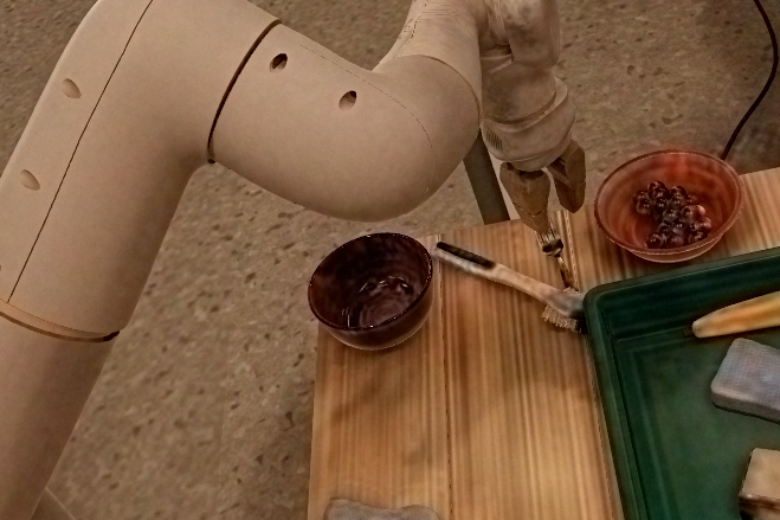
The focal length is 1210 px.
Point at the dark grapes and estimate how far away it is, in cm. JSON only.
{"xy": [676, 206], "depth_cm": 130.1}
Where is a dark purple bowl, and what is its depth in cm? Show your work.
Pixel: (359, 283)
Endpoints: (308, 290), (434, 290)
Span in pixels = 434 - 308 = 126 px
True span ≈ 14.1 cm
Distance from the camera = focal length * true span / span in pixels = 1210 * 14.1 / 126 = 135.4 cm
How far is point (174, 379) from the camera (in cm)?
199.9
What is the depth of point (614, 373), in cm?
117.2
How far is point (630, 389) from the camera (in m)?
1.19
